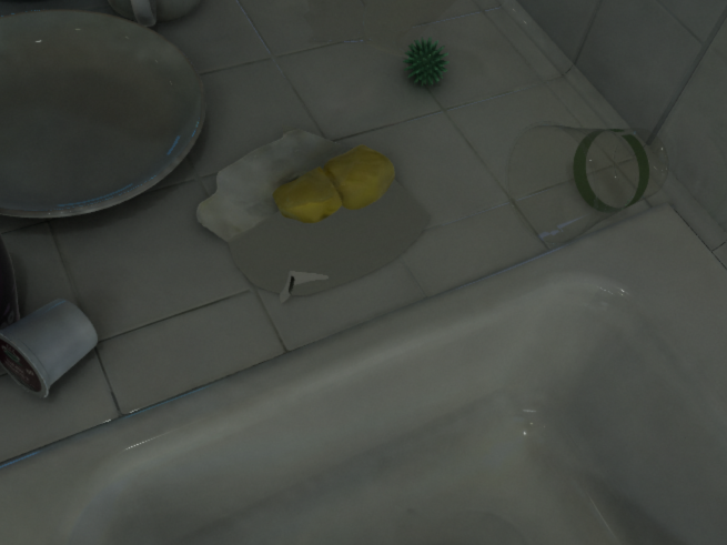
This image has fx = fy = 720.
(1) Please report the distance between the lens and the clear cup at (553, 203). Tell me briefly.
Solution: Roughly 58.2 centimeters from the viewpoint.
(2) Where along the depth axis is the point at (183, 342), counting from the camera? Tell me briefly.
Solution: I'd say 48.2 centimeters.
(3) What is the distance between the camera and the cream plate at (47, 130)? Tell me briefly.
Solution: The depth is 56.9 centimeters.
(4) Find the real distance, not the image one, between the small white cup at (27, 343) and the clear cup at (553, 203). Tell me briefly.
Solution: Just about 39.7 centimeters.
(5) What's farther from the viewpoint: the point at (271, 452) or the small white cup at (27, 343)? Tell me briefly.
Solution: The point at (271, 452) is the more distant one.
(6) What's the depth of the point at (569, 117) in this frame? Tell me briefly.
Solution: Roughly 65.3 centimeters.
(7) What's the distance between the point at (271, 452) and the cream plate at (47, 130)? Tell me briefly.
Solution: Best guess: 30.1 centimeters.
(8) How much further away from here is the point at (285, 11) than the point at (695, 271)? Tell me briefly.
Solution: Around 13.6 centimeters, I think.
